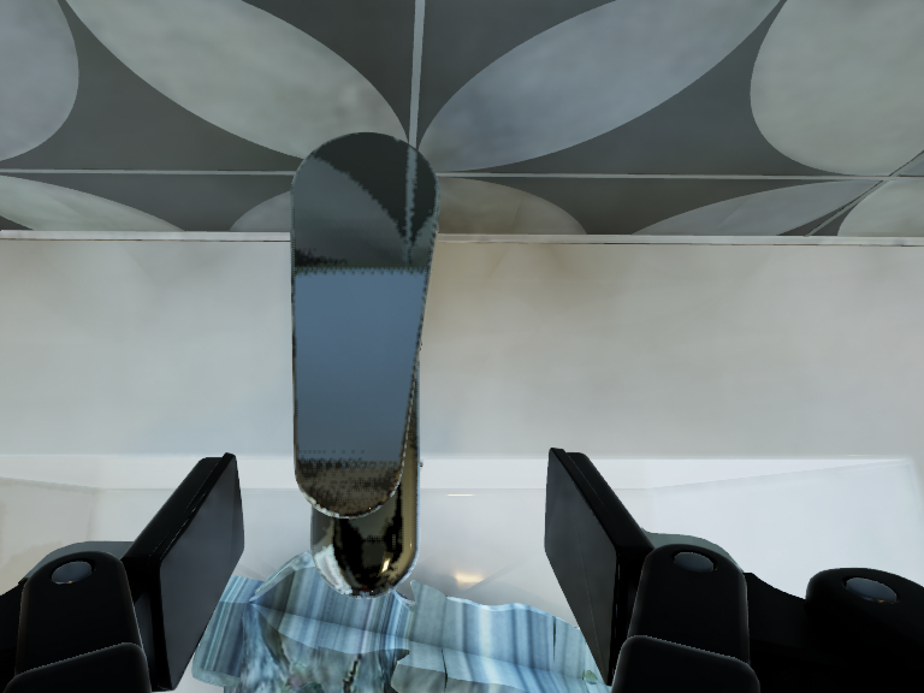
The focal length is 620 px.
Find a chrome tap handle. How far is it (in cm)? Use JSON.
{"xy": [347, 270], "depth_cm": 17.9}
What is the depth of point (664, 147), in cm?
26.6
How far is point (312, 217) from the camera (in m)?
0.185
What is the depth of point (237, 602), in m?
0.342
